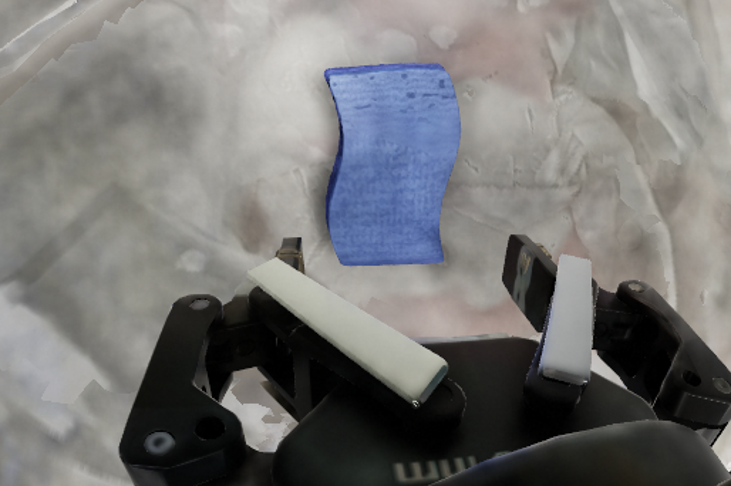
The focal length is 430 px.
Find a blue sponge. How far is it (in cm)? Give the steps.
Pixel: (380, 148)
Edge pixels: (334, 165), (453, 164)
Span in pixels = sqrt((453 - 334)^2 + (165 - 164)^2) = 119 px
Physical span ≈ 6.5 cm
Distance from the camera = focal length * physical span / span in pixels = 430 * 6.5 / 119 = 23.5 cm
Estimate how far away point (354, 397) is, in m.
0.081
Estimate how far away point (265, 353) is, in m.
0.116
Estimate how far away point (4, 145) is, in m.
0.117
